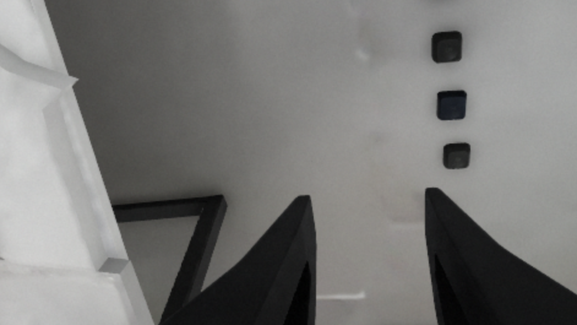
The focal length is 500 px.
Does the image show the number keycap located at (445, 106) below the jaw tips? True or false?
False.
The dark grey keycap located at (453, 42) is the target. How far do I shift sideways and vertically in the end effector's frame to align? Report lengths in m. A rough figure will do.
Right: 0.05 m, down: 0.03 m.
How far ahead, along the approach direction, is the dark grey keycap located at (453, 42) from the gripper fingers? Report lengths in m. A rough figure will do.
0.17 m.
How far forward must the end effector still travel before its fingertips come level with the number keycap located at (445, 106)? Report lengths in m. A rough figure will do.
0.17 m.
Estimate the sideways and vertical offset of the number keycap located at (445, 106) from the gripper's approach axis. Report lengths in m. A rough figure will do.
Right: 0.05 m, down: 0.07 m.
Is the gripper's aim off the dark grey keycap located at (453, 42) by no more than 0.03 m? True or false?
False.
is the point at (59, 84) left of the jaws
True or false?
True.
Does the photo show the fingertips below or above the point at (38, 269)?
Above.
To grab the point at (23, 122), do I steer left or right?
Left.
